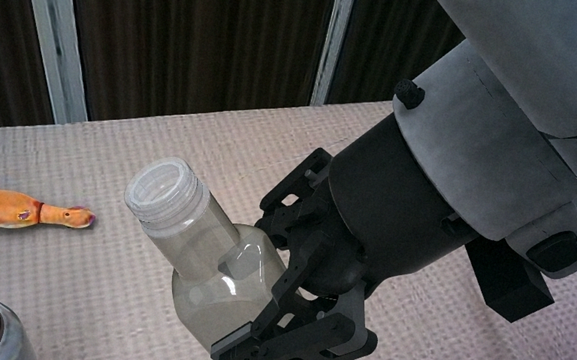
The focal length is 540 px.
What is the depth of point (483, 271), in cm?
28.3
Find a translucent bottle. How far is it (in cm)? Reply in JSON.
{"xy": [224, 271], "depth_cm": 29.2}
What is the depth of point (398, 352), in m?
0.54
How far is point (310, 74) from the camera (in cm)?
106.4
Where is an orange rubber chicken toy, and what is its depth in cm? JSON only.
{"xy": [19, 214], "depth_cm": 54.2}
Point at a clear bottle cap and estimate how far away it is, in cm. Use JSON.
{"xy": [145, 184], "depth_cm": 27.0}
